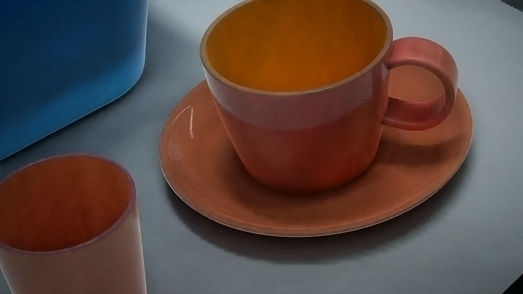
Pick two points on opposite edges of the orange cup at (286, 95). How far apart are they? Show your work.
Physical size ≈ 5.7 cm
Edges: (226, 132), (392, 32)
Size in the image = sqrt((392 - 226)^2 + (132 - 32)^2) = 194 px
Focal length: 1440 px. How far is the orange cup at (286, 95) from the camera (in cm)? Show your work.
Distance = focal length * physical size / size in the image = 1440 * 5.7 / 194 = 42.3 cm
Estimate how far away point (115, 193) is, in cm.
38.7
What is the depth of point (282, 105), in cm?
40.7
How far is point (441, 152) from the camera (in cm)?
44.2
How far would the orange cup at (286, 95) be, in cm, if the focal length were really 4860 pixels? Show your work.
Distance = focal length * physical size / size in the image = 4860 * 5.7 / 194 = 142.8 cm
